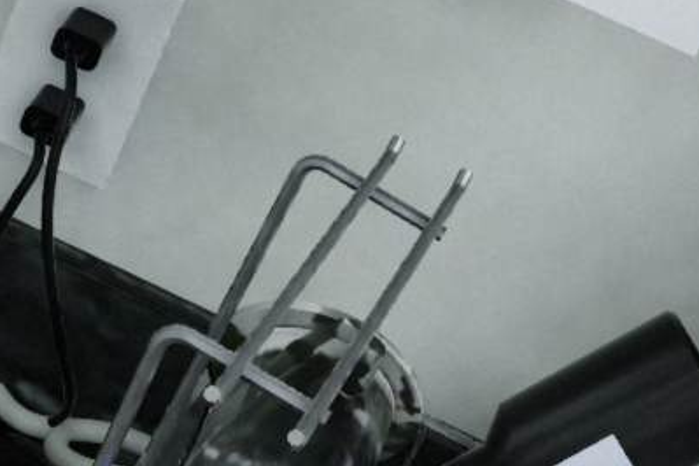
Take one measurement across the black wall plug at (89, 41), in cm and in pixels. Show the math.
Actual size ≈ 2.5 cm
Endpoints: (59, 27), (106, 50)
Size in pixels = √((106 − 59)² + (50 − 27)²) = 52 px
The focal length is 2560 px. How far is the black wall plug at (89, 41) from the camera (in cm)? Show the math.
Depth = focal length × actual size ÷ size in pixels = 2560 × 2.5 ÷ 52 = 123.1 cm
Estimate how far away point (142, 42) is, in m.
1.24
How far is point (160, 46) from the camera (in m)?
1.24
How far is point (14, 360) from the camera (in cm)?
131.0
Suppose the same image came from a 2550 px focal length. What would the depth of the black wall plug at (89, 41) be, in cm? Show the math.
Depth = focal length × actual size ÷ size in pixels = 2550 × 2.5 ÷ 52 = 122.6 cm
